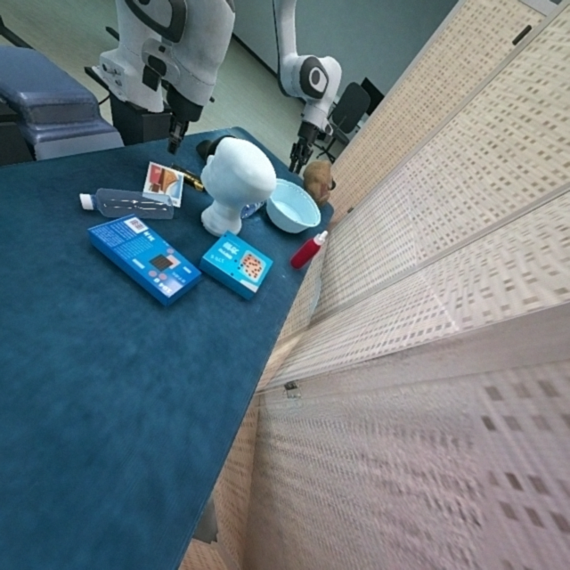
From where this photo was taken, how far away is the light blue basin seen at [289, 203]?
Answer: 91.2 centimetres
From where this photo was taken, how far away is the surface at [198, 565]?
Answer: 60.2 centimetres
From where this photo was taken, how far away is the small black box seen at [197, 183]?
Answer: 66.5 centimetres
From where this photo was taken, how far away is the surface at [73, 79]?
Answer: 59.9 centimetres
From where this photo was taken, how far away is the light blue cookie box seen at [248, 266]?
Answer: 56.0 centimetres
